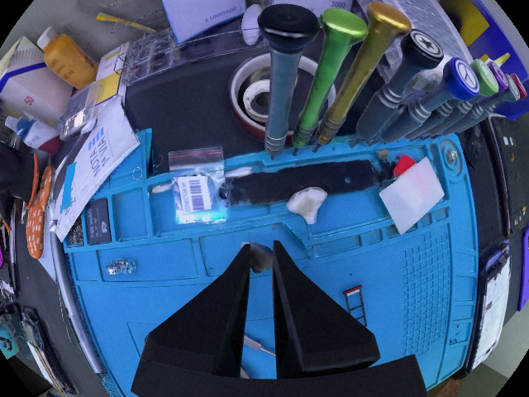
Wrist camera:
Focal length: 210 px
Which is nearer to the fingers' tips: the white receipts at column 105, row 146 or the white card at column 421, row 177?
Closest is the white card.
Along the gripper's pointing direction, how far is the fingertip plane from the tape rolls at column 254, row 127? I need it in mm.
Approximately 68 mm.
So if I just push forward from here, do I pass within 20 mm of the tape rolls at column 254, row 127?
no
How far ahead along the tool axis is the small zip bag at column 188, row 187 from the TCP? I need it in mm.
Around 48 mm to go.
Left of the end effector or right of it, where's the small zip bag?
Pretty sure it's left.
